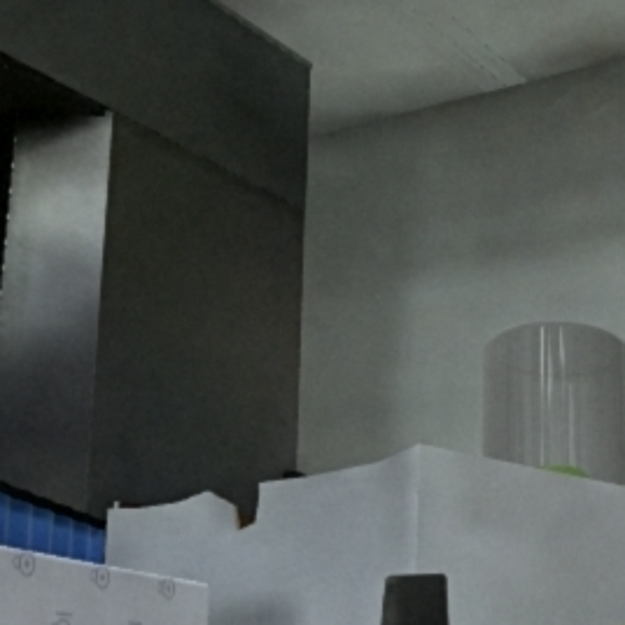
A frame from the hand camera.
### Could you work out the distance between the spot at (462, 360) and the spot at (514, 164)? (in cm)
Just about 14.7 centimetres.

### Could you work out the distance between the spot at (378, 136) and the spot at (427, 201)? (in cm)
Just about 7.7 centimetres.

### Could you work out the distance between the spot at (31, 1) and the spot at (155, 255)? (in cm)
Just about 14.6 centimetres.

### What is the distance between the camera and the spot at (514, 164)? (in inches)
The depth is 39.5 inches.

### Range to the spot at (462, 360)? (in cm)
About 98.8 centimetres from the camera.

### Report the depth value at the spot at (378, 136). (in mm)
It's about 1084 millimetres away.

